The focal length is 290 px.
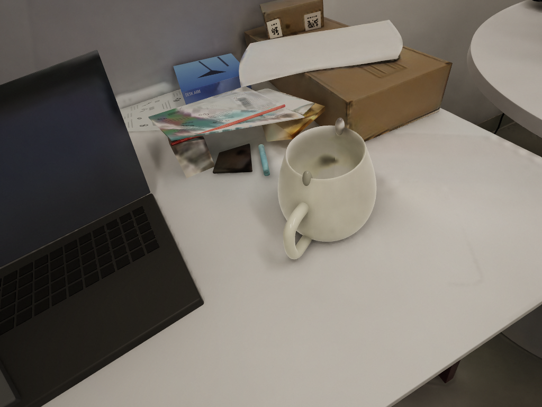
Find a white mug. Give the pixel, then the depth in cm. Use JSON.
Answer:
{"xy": [334, 170], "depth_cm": 40.8}

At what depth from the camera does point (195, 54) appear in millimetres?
707

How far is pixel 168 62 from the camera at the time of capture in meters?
0.69

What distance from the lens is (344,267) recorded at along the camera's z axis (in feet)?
1.08

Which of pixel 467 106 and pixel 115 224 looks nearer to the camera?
pixel 115 224

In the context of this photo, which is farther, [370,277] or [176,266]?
[176,266]

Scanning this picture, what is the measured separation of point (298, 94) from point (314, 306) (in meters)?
0.40

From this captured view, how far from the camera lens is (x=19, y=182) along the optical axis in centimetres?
37.7

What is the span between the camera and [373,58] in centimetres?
47.6

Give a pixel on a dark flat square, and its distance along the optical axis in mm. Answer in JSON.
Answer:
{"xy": [236, 158], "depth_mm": 489}

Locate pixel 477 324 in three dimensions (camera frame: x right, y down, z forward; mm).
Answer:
(188, 110, 269)

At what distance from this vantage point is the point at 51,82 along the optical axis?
363mm

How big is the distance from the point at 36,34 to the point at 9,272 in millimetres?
467

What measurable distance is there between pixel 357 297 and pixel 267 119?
287 mm

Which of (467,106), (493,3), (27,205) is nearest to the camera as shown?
(27,205)

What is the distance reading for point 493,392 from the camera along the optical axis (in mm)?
815

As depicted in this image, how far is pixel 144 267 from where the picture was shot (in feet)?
1.16

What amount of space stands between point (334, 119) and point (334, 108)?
20mm

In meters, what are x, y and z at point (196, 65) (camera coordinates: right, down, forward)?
(-0.171, -0.316, 0.679)

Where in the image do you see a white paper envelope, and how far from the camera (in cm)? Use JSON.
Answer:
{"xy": [269, 57], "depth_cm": 54.6}
